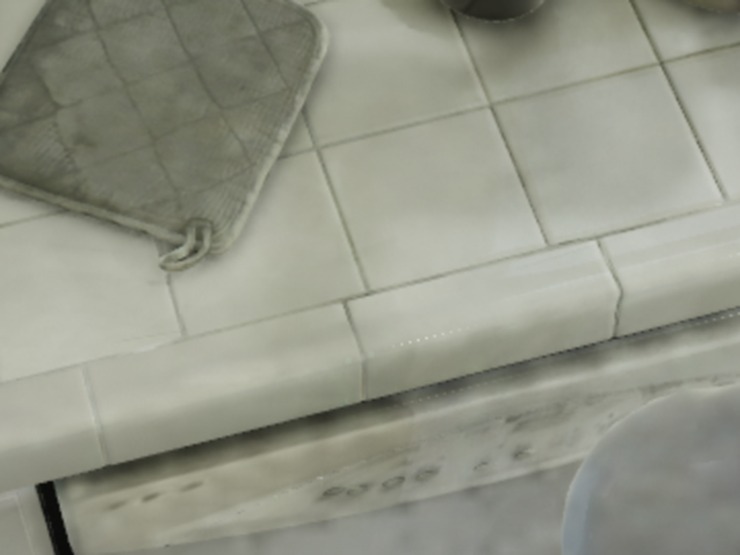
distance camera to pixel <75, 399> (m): 1.27
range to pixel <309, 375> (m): 1.29
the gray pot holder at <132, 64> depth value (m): 1.39
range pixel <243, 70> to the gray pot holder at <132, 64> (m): 0.07
